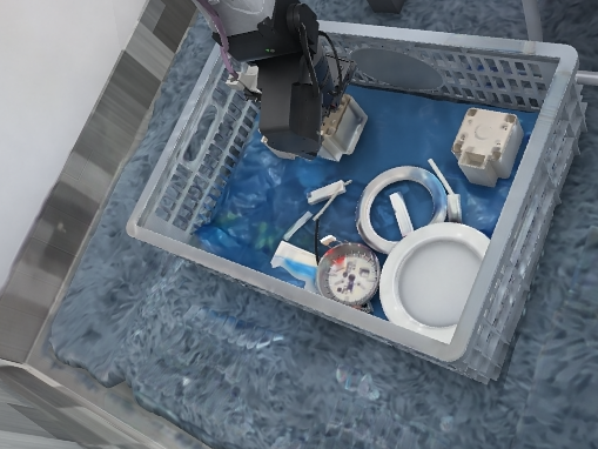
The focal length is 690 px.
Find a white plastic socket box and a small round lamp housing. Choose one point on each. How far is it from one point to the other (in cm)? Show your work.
White plastic socket box: at (499, 134), depth ~ 79.4 cm
Small round lamp housing: at (348, 261), depth ~ 88.6 cm
Gap in the image plane ~ 22.5 cm
Depth gap = 88.6 - 79.4 = 9.2 cm
Total distance = sqrt(gap in the image plane**2 + depth gap**2) = sqrt(22.5**2 + 9.2**2) = 24.3 cm
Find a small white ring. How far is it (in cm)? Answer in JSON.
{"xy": [441, 195], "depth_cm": 85.2}
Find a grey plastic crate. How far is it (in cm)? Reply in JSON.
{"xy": [398, 68], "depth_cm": 89.2}
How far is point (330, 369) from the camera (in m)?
0.85
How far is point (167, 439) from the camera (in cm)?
95.2
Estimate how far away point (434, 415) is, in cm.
76.5
